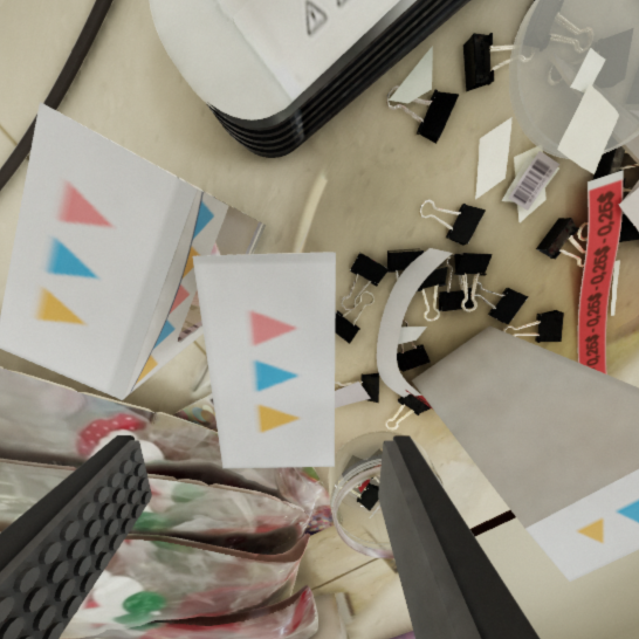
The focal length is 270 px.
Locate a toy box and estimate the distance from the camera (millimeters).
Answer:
[253,390], 93 millimeters

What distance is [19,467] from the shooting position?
7.44 inches

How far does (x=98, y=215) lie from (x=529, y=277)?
275 mm

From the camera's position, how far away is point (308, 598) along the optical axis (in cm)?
23.9

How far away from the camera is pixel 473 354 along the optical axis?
0.219m

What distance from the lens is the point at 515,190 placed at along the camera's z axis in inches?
8.09

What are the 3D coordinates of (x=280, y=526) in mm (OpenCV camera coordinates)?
(-38, 198, 240)

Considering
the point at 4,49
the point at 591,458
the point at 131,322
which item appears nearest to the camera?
the point at 131,322

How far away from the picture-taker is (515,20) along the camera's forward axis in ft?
0.625

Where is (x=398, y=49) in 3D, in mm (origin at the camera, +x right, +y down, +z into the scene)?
(46, -158, 177)

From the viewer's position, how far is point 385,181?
8.22 inches

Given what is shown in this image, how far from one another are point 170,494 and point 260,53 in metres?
0.292

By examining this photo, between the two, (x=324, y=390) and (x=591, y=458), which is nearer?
(x=324, y=390)

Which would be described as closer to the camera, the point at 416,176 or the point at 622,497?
the point at 622,497

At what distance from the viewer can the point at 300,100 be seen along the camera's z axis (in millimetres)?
152

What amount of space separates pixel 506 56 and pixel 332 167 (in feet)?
0.419

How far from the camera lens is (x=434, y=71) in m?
0.195

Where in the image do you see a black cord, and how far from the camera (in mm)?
(80, 43), 181 mm

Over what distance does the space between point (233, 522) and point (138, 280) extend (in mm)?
230
